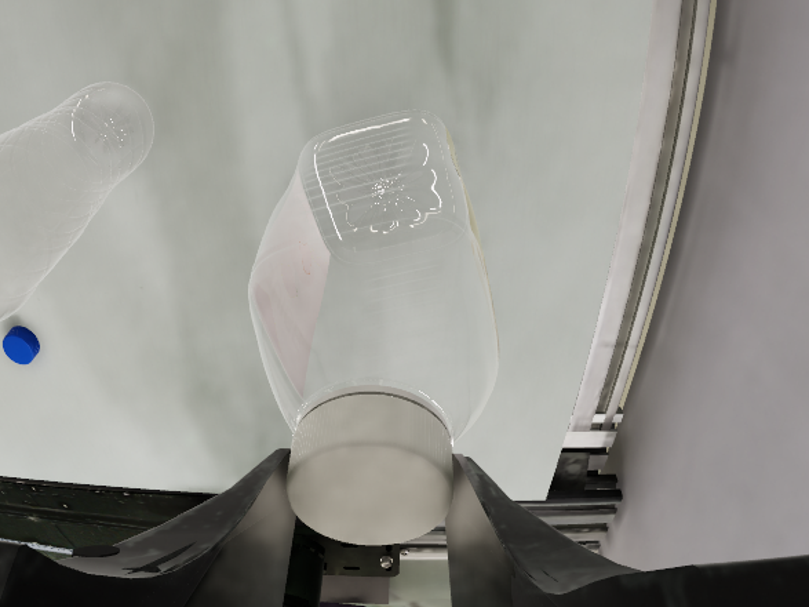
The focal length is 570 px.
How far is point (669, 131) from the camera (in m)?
0.297
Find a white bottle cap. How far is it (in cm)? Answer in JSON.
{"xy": [365, 473], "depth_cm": 13.3}
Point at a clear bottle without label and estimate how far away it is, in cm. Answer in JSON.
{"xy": [14, 207], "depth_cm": 16.8}
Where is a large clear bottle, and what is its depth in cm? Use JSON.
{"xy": [408, 306], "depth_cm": 14.9}
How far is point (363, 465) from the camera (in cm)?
13.1
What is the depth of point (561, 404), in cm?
41.6
